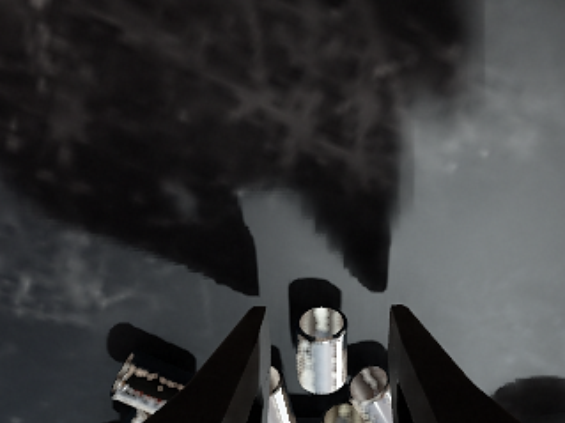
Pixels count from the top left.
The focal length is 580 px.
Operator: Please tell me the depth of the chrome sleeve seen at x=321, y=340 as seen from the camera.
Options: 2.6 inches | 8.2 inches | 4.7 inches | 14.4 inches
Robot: 4.7 inches
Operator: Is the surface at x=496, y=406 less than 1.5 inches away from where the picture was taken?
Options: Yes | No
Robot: No
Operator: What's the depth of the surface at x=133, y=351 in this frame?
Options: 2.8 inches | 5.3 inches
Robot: 5.3 inches
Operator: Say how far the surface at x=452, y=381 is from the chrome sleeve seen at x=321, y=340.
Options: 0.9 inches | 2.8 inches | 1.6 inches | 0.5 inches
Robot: 1.6 inches
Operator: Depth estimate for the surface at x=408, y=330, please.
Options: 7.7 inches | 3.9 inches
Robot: 3.9 inches
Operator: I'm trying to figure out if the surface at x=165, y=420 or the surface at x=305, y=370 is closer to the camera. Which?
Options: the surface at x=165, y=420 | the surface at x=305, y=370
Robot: the surface at x=165, y=420
